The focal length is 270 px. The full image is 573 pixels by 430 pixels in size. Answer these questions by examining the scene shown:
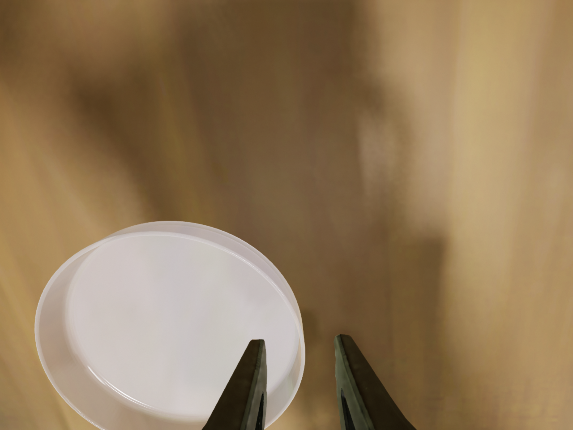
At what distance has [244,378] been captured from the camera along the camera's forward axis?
0.236ft

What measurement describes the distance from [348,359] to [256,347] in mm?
29

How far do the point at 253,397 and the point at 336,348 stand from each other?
0.034 metres

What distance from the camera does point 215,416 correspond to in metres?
0.060

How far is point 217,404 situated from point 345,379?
0.112ft

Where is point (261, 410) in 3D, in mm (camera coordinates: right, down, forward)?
(-8, 58, 80)

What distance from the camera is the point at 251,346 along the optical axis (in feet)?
0.285

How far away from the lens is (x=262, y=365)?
84 mm

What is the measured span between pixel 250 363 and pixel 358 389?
0.099ft

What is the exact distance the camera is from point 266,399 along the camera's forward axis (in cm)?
8.8

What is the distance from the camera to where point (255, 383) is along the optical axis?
2.74 inches

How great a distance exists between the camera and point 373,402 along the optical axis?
0.062 metres

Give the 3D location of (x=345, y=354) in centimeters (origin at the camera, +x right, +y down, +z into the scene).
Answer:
(1.7, 4.1, 8.0)

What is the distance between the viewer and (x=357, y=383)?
68mm

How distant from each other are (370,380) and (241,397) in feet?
0.107

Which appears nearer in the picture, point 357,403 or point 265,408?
point 357,403

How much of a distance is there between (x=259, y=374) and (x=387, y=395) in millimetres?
33

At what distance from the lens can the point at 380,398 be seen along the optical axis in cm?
6.3

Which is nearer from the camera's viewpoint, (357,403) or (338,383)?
(357,403)

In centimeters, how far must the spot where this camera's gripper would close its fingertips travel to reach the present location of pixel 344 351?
1.9

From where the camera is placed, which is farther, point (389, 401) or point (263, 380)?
point (263, 380)

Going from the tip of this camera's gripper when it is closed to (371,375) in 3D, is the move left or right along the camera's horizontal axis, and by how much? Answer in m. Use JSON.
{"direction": "right", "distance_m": 0.018}

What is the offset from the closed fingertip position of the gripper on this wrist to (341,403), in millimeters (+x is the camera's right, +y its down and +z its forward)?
(12, 10, -13)

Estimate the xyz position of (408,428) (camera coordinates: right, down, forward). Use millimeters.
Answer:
(25, 44, 55)
